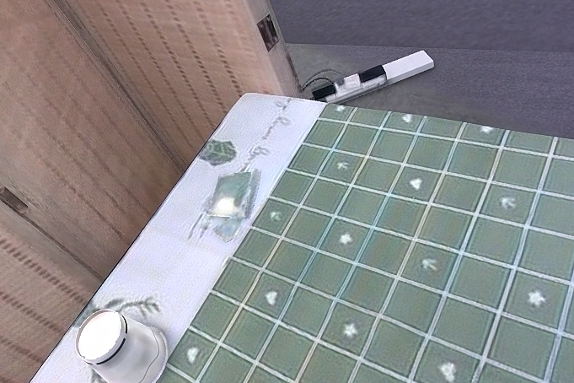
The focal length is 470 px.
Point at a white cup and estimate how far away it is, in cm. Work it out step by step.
Location: (128, 341)
Opposite edges: (91, 315), (157, 381)
Size in the image = sqrt((157 - 91)^2 + (381 - 315)^2) = 93 px
Actual size: about 10.3 cm
Depth = focal length * actual size / size in the image = 470 * 10.3 / 93 = 52.1 cm
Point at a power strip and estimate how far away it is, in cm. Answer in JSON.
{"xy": [390, 69], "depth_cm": 178.6}
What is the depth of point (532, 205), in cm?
50.4
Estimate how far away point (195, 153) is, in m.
1.187
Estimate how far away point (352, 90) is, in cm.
178.5
